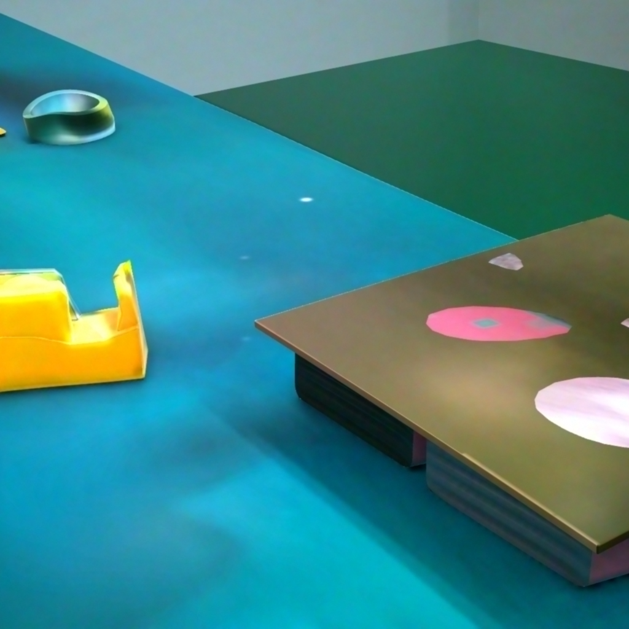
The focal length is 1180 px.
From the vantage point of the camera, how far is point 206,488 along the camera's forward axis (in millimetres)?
774

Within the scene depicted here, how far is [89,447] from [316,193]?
56.1cm

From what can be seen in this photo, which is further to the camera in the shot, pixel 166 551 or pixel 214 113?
pixel 214 113

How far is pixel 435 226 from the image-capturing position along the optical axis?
1.203m

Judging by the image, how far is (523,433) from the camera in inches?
26.55

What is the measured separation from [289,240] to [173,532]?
503mm

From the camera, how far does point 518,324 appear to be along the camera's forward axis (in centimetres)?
80.5

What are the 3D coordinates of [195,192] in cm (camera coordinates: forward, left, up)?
(133.6, 13.4, 13.8)

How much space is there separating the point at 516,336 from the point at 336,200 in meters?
0.531

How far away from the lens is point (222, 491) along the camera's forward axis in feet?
2.526

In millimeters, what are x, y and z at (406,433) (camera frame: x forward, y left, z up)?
(776, -60, -78)

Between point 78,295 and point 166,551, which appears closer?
point 166,551

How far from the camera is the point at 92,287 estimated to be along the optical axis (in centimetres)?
109.5

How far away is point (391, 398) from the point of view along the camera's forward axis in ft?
2.358

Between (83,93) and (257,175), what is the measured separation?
363mm

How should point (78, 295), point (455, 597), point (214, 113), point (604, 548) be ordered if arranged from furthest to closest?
point (214, 113) > point (78, 295) > point (455, 597) > point (604, 548)

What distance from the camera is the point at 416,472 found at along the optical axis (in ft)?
2.560
